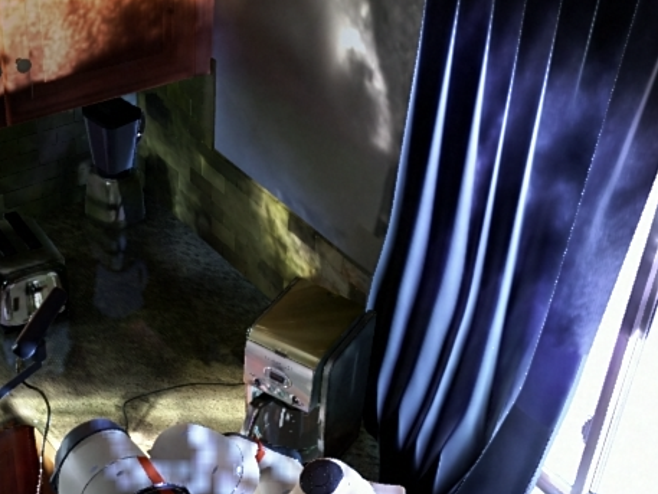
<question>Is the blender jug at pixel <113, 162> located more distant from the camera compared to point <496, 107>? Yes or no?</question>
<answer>yes</answer>
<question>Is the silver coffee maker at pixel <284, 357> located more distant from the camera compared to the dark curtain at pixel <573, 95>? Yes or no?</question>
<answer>yes</answer>
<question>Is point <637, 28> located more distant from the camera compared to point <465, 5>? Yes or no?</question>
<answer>no</answer>
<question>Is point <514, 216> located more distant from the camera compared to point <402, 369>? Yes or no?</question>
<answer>no</answer>
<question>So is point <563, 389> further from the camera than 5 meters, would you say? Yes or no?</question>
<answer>no</answer>
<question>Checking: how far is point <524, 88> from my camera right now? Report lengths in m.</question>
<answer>The depth is 1.88 meters.</answer>
